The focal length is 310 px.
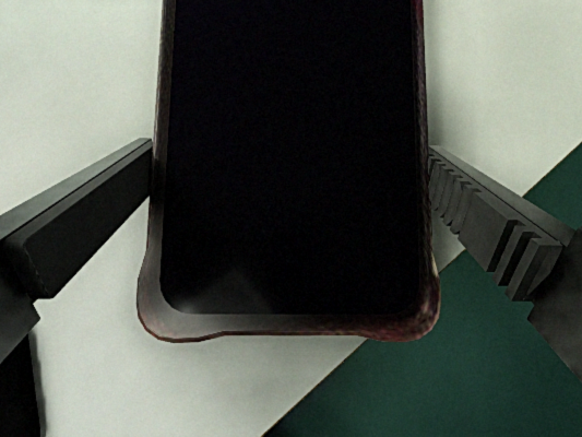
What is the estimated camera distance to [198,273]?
82 millimetres

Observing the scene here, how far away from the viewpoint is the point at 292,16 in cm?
9.0

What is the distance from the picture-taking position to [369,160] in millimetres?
86

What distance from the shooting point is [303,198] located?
0.084 metres

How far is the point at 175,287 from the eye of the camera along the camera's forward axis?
0.081m

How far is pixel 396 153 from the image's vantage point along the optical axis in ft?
0.282

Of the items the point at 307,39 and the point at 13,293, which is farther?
the point at 307,39

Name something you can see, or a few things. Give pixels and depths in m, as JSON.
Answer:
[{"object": "black phone", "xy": [304, 116], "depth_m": 0.087}]

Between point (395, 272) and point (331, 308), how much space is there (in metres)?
0.020

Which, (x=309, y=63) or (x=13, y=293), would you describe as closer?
(x=13, y=293)

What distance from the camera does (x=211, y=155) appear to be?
3.36 inches

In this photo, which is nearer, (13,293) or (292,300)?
(13,293)

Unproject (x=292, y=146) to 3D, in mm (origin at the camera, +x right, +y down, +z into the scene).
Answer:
(0, -20, 86)

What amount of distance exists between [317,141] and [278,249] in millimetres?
32

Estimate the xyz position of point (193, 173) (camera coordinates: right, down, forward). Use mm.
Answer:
(-26, -12, 85)

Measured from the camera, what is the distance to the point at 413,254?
0.272 feet

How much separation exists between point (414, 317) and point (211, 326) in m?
0.054

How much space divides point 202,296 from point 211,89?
0.189ft
